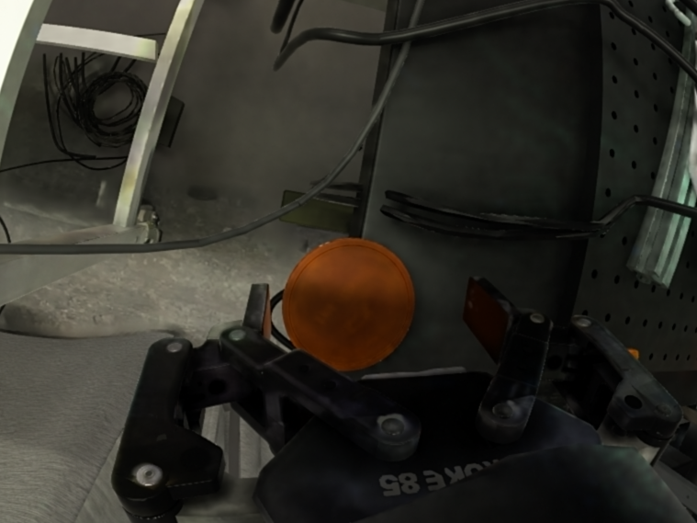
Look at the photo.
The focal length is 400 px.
### How far would I have to move to get from the round orange coaster at (321, 313) to point (499, 93) in a straight line in millimetres? Answer in a sentence.
They're about 153 mm apart.

### I'd like to know the distance between point (342, 225) and point (95, 361). Measure in millimetres. Answer in a sentence.
It's about 634 mm.

### distance from camera to the round orange coaster at (321, 313) in millimetres? Answer in a sentence.
It's 191 mm away.

### Given point (589, 151) and point (227, 428), return the one farther from the camera. Tell me briefly.
point (227, 428)

### Find the distance between point (499, 93) and the camera. Measure in millimetres. Tell me briefly.
Close to 199 mm.

